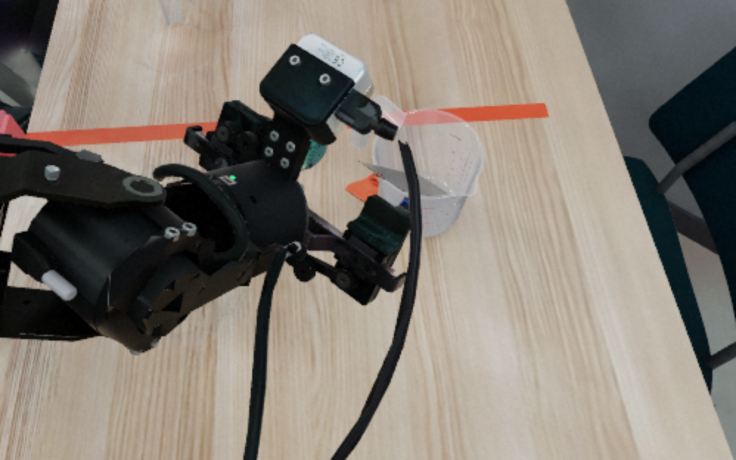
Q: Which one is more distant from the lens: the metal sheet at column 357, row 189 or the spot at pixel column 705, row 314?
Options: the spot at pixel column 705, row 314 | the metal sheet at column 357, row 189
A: the spot at pixel column 705, row 314
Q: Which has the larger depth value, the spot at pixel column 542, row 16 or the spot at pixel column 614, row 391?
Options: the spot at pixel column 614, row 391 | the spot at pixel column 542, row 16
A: the spot at pixel column 542, row 16
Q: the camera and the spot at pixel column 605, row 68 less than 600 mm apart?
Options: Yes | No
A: No
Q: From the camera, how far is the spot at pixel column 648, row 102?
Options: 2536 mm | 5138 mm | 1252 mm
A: 1252 mm
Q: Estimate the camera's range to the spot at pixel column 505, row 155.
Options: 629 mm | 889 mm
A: 629 mm
